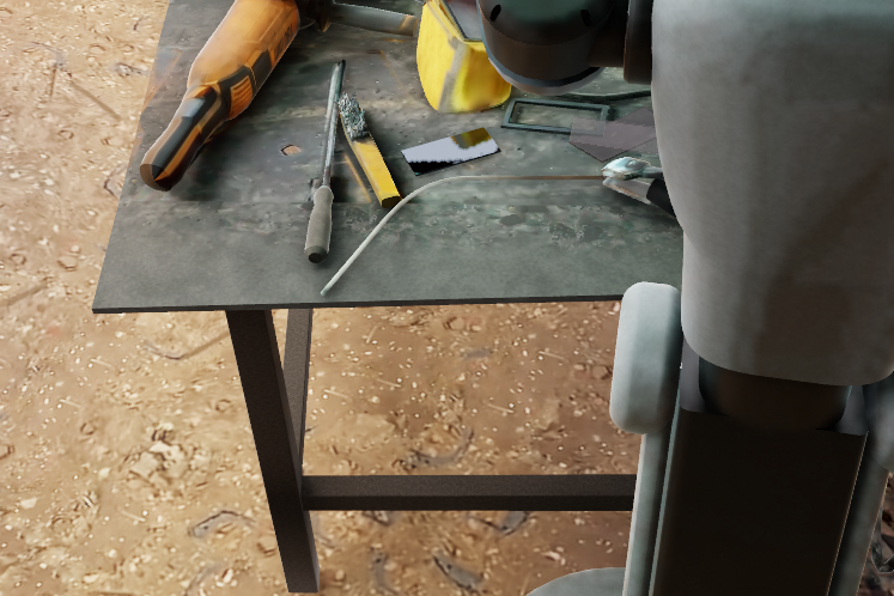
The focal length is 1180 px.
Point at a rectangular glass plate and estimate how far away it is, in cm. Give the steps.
Position in the image: (444, 157)
Endpoints: (408, 163), (493, 139)
Span in the image = sqrt((493 - 408)**2 + (163 - 139)**2) = 88 px
True span ~ 11.0 cm
Depth = focal length * true span / span in the image = 1180 * 11.0 / 88 = 147.5 cm
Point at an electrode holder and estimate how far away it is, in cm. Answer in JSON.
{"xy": [660, 196], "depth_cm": 128.3}
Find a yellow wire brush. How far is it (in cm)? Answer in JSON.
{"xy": [372, 158], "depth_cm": 142.3}
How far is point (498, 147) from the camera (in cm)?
142.8
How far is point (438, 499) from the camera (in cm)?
170.9
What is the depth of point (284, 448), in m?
1.65
